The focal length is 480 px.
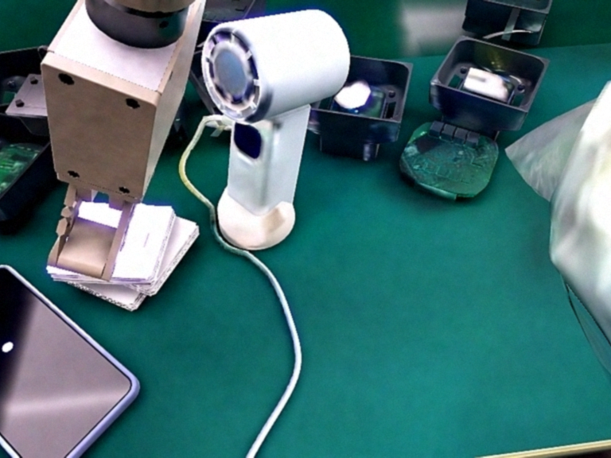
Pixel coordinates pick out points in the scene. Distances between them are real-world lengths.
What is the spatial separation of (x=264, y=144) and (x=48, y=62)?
178 millimetres

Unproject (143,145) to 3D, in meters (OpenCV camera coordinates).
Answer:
(-0.067, -0.035, 0.202)

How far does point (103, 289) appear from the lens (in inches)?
14.65

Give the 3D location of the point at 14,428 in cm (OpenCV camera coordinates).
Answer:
(-18.4, 12.7, 31.5)

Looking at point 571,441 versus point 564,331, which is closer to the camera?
point 571,441

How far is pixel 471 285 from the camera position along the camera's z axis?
1.219 feet

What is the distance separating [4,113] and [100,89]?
1.114 ft

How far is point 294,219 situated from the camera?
1.356 ft

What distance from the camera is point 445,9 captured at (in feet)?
1.998

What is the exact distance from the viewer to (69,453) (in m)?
0.304

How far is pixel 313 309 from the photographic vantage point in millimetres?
366

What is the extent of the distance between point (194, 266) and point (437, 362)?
20.2 cm

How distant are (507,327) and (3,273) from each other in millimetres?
388

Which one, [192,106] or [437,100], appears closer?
[437,100]

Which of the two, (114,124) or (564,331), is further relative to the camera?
(564,331)

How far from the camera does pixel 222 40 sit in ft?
0.971

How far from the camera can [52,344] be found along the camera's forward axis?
348mm
